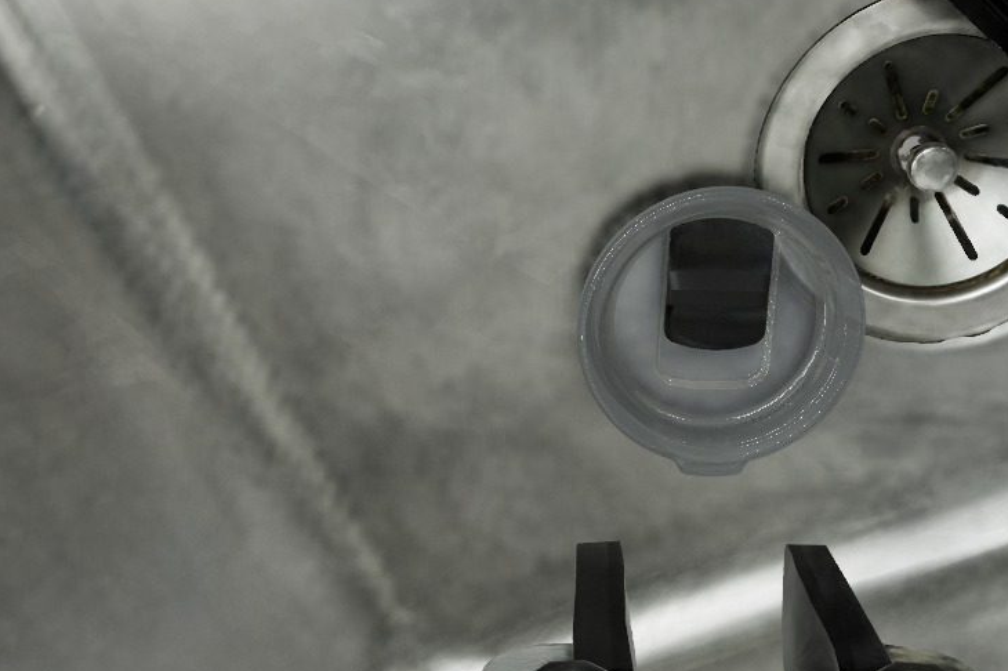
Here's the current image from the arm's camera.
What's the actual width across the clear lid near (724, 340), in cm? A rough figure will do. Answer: About 9 cm
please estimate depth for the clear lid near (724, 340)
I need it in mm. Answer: About 292 mm
